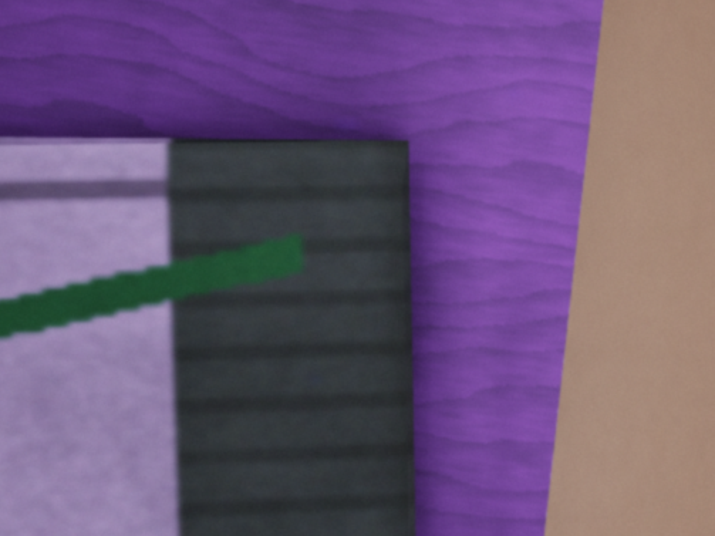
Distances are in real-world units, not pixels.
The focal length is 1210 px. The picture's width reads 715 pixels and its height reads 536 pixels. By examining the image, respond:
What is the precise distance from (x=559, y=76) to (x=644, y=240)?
3.69 inches

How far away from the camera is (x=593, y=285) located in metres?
0.26

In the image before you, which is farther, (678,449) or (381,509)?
(678,449)

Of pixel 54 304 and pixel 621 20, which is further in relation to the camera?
pixel 621 20

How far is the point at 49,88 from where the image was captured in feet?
0.55

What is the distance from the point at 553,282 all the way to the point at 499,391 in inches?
0.70

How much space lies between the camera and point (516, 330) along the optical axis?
17.4 centimetres

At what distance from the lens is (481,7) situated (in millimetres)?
170

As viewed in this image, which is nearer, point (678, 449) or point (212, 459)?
point (212, 459)

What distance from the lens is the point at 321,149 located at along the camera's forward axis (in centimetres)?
16.4

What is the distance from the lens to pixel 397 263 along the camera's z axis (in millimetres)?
164

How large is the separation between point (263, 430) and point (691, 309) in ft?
0.42

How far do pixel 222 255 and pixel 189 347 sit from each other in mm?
13

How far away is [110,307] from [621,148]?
133 millimetres

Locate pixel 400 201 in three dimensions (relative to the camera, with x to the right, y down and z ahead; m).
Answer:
(0.006, -0.009, 0.163)

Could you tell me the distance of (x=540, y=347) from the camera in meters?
0.17

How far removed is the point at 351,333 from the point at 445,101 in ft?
0.12

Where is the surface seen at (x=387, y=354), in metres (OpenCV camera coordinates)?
(0.004, 0.012, 0.164)

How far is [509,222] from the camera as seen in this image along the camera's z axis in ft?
0.57

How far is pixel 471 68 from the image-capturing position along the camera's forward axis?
6.73 inches

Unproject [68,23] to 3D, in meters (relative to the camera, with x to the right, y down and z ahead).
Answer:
(-0.039, -0.033, 0.167)
